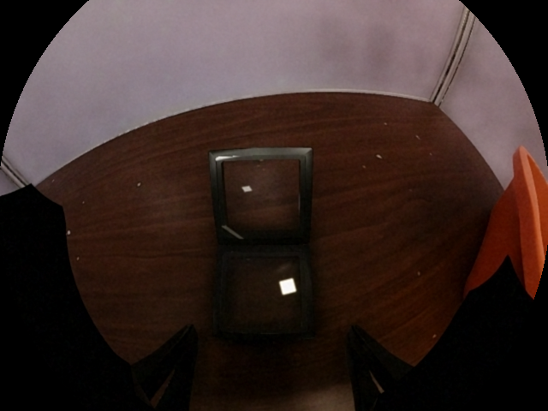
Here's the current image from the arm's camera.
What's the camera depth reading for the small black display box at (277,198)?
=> 12.6 centimetres
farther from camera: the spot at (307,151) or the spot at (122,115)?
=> The spot at (122,115)
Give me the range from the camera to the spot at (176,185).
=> 17.7 centimetres
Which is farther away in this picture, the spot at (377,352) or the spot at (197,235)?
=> The spot at (197,235)
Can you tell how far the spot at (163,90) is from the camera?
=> 24.0 centimetres
